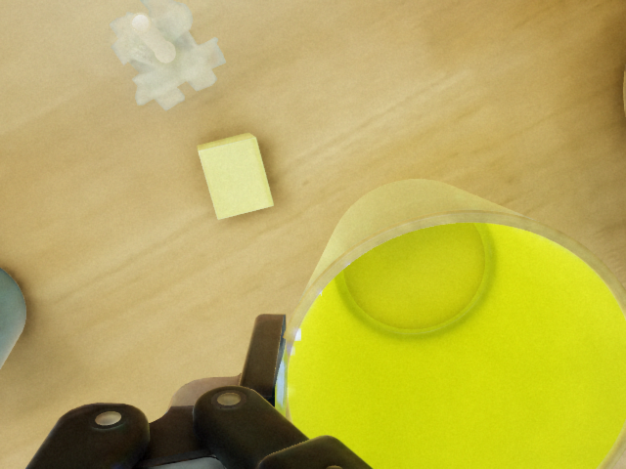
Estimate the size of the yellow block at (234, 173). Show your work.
Actual size ≈ 3.7 cm
Endpoints: (225, 138), (245, 212)
Apparent size = sqrt((245 - 225)^2 + (212 - 138)^2) = 77 px
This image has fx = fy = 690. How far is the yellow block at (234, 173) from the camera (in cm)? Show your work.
Distance from the camera = focal length * actual size / apparent size = 690 * 3.7 / 77 = 33.2 cm
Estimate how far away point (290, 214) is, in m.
0.355
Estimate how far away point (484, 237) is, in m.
0.218
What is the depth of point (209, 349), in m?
0.376
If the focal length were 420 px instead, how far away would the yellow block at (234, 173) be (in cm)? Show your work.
Distance from the camera = focal length * actual size / apparent size = 420 * 3.7 / 77 = 20.2 cm
